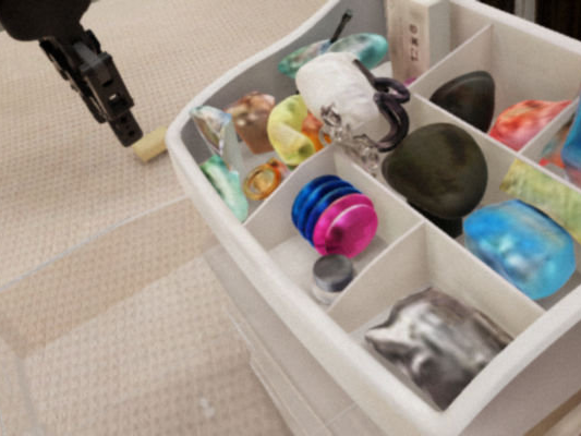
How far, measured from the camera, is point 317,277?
249 mm

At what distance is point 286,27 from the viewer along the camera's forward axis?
2.697ft

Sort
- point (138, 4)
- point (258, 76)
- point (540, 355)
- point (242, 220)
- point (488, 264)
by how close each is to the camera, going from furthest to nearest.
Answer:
point (138, 4), point (258, 76), point (242, 220), point (488, 264), point (540, 355)

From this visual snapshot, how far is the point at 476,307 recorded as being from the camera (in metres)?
0.230

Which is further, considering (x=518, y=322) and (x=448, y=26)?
(x=448, y=26)

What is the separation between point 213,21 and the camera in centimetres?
87.9

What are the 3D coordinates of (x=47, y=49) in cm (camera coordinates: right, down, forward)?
(-20.7, -14.3, 53.0)

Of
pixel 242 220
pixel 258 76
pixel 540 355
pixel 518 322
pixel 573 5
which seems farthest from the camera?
pixel 573 5

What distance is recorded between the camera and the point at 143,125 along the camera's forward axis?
723 mm

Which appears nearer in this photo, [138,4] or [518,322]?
[518,322]

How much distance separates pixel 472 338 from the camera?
0.216m

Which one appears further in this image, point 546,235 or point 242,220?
point 242,220

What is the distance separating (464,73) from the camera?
11.40 inches

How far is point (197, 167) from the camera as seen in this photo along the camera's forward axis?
0.986 feet

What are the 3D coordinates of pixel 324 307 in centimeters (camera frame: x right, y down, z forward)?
(1.4, 3.6, 25.4)

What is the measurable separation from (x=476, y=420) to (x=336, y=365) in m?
0.055

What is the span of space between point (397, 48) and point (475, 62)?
4.7 centimetres

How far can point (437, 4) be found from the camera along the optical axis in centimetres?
29.0

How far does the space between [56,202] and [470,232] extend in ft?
1.730

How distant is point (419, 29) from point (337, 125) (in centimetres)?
8.1

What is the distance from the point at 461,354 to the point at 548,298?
4.8 centimetres

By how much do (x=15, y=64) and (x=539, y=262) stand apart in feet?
2.879

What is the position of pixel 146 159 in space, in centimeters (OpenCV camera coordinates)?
(-15.3, -6.2, 66.6)
